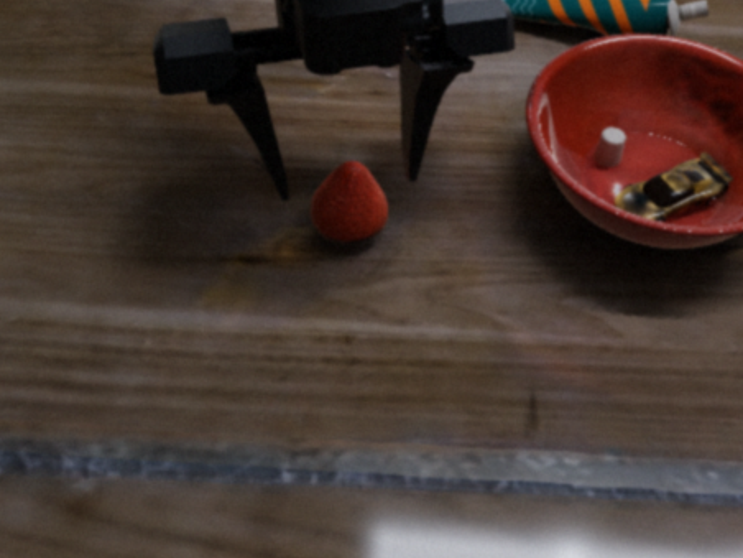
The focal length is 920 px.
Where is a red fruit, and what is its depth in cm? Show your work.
Location: (352, 211)
Edges: (322, 236), (376, 181)
Span in the image = √((376 − 322)² + (236 − 181)²) = 77 px
Real span ≈ 4.4 cm
Depth = focal length × real span ÷ span in the image = 920 × 4.4 ÷ 77 = 52.6 cm
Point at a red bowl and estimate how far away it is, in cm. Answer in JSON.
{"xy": [605, 79], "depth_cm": 58.8}
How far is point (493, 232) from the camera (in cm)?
54.3
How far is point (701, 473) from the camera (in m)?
0.445
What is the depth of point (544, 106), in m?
0.551
